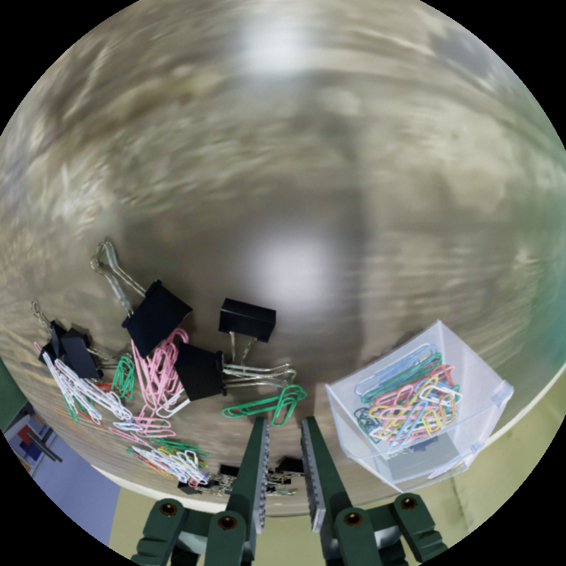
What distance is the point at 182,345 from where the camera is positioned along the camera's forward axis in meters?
0.082

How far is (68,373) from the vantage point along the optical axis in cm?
8.8

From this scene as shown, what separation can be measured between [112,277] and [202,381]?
0.062 meters

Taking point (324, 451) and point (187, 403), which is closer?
point (324, 451)

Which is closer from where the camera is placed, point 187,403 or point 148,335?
point 148,335

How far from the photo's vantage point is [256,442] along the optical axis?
0.285ft

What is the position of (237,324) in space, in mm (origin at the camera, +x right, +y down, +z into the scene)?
(-18, 16, 82)

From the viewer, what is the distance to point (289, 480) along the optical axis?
154 millimetres

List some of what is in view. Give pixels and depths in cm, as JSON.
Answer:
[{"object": "binder clip", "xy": [203, 363], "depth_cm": 7.9}]

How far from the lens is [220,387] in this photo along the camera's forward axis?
0.094 m

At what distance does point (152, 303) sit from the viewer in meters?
0.077

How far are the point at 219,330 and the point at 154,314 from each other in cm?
2.8

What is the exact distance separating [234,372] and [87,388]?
4.48 inches

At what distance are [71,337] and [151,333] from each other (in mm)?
69

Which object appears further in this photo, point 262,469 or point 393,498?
point 393,498

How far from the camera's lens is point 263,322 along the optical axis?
3.13 inches

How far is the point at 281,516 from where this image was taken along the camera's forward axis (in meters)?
0.265

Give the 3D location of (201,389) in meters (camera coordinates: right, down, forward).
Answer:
(-0.038, 0.050, 0.088)
